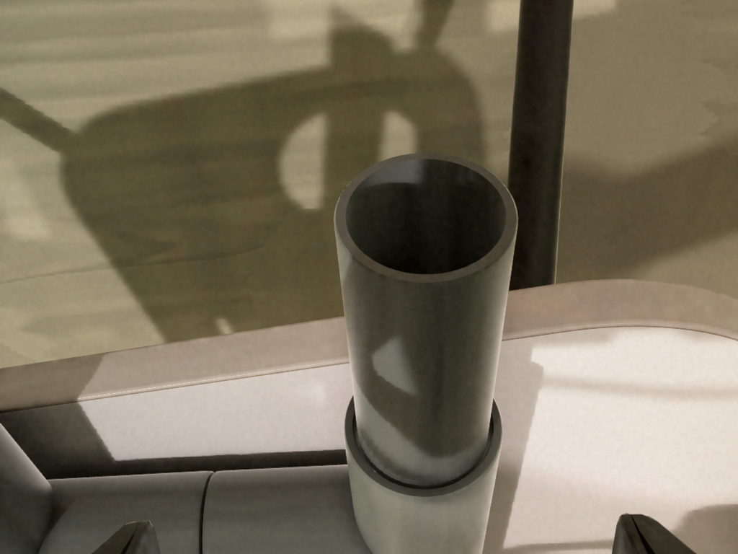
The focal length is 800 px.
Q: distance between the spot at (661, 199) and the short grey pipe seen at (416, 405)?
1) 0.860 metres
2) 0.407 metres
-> 2
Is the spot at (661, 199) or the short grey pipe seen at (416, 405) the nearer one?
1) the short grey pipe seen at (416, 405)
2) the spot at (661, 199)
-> 1
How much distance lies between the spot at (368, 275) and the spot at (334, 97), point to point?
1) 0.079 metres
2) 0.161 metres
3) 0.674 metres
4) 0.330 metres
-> 4
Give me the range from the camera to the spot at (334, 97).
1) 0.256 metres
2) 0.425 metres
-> 2
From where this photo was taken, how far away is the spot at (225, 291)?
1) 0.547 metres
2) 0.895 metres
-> 1
